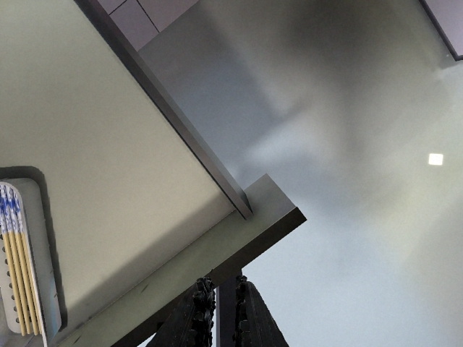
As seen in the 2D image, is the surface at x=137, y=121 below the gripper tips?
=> Nope.
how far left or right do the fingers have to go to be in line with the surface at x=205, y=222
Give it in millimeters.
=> Something like 46mm left.
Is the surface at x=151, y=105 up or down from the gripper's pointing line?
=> Shift down.
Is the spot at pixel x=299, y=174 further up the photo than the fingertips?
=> Yep.
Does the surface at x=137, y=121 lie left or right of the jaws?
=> The surface at x=137, y=121? left.
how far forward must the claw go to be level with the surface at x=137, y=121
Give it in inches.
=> Close to 15.3in.
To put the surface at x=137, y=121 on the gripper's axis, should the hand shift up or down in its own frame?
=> It's down in the gripper's frame.
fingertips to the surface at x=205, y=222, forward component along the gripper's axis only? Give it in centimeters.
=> 35.4cm forward.
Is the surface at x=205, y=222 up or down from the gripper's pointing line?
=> Go down.
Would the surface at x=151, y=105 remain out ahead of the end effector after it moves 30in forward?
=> Nope.
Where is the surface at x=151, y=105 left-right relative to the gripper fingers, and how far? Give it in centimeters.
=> Something like 12.2cm left.
